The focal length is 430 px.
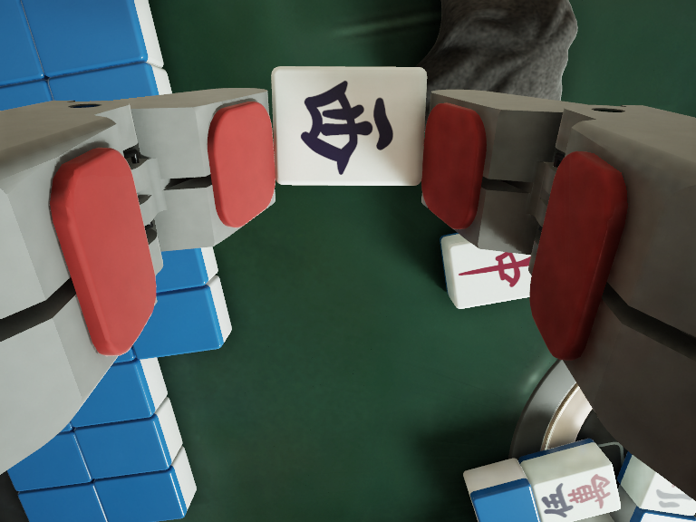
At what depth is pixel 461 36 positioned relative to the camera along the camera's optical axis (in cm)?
17.8

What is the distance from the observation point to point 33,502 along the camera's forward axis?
0.25 metres

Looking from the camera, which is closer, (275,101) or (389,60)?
(275,101)

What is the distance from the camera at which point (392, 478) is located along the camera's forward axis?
26.8 centimetres

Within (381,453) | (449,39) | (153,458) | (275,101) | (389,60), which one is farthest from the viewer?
(381,453)

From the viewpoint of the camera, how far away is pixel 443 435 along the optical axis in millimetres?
259

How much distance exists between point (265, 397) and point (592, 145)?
22.9 centimetres

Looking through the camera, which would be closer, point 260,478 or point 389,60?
point 389,60

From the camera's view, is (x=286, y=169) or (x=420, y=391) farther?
(x=420, y=391)

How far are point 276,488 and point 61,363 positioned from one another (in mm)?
249

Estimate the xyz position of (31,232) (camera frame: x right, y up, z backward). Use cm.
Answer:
(-3.8, 0.3, -5.1)

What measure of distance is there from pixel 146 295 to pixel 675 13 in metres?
0.25

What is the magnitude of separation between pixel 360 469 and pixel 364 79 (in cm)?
23.0

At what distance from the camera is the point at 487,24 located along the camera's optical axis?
172 millimetres

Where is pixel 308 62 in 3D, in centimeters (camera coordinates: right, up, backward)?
(-1.9, 9.5, -20.5)

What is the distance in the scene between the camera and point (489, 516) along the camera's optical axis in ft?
0.81

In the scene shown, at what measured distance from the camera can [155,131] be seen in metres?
0.10

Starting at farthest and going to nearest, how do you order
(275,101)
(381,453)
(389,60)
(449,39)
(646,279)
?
(381,453), (389,60), (449,39), (275,101), (646,279)

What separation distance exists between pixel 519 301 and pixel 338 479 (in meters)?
0.15

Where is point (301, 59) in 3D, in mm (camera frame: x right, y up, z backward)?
(-22, 96, -205)

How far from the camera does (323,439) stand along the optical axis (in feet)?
0.85

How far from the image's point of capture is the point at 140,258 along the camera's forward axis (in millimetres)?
75

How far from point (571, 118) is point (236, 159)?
0.08m
